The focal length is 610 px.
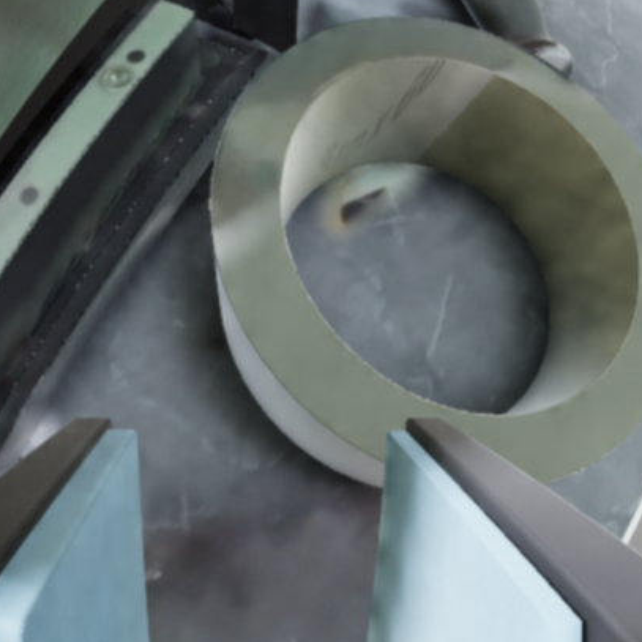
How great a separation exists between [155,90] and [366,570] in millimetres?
143

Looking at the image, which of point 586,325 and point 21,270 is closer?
point 21,270

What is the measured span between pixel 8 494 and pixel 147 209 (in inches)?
5.19

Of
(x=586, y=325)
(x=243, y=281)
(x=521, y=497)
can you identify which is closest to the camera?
(x=521, y=497)

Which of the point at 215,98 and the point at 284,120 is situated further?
the point at 215,98

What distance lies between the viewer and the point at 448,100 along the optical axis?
162 mm

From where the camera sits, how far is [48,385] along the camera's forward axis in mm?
149

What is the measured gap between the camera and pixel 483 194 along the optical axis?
0.653 ft

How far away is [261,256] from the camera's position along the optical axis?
0.125 meters

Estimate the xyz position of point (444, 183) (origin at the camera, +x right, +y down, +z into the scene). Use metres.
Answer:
(0.041, -0.046, 0.198)

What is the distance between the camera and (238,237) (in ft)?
0.413

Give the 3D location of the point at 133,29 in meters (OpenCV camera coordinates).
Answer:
(-0.044, -0.075, 0.138)

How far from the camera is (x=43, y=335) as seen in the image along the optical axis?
15.3cm

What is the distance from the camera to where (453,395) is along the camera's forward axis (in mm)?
177

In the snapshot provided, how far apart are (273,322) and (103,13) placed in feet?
0.271

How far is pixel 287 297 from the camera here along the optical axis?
0.406ft

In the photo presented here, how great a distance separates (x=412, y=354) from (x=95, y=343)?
0.303 ft

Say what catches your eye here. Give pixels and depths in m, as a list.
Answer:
- large tape roll [352, 87]: 0.147 m
